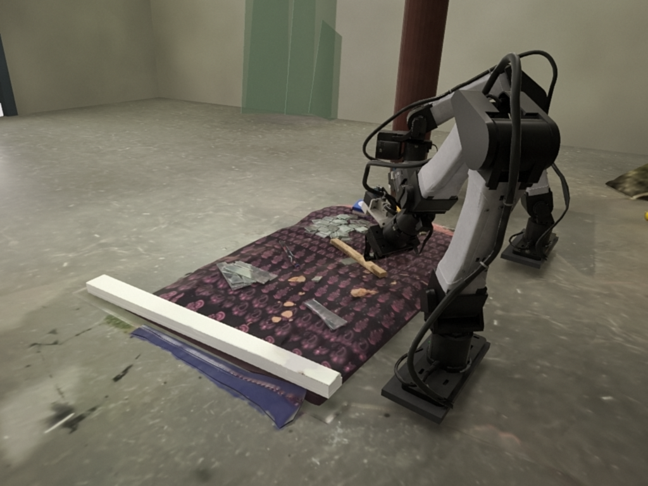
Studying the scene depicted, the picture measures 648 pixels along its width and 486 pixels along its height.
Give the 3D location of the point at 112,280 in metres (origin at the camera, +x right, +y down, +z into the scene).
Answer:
(-0.445, 0.079, 0.975)

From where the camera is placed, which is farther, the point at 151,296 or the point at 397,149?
the point at 397,149

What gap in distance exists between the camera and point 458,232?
64.9 cm

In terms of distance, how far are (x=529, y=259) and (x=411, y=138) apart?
41.5 cm

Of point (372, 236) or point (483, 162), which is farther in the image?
point (372, 236)

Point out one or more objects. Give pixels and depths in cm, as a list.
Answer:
- long white bar [117, 291]: 93.4 cm
- clear glass strip [330, 317]: 88.6 cm
- wooden straightedge [343, 246]: 116.2 cm

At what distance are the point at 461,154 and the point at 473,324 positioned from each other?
10.32 inches

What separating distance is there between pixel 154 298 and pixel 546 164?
28.51 inches

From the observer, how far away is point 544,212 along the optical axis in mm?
1138

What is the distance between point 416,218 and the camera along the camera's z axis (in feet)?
2.75

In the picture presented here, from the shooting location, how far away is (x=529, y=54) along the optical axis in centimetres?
104.1

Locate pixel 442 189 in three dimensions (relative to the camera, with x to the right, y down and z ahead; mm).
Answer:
(188, -85, 732)

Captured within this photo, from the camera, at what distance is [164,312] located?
862 mm

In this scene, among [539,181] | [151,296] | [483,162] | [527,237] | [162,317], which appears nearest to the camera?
[483,162]

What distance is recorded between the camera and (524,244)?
1.20 metres

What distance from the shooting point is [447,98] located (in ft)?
3.58

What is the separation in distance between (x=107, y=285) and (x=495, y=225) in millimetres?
768

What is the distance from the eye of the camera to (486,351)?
800mm
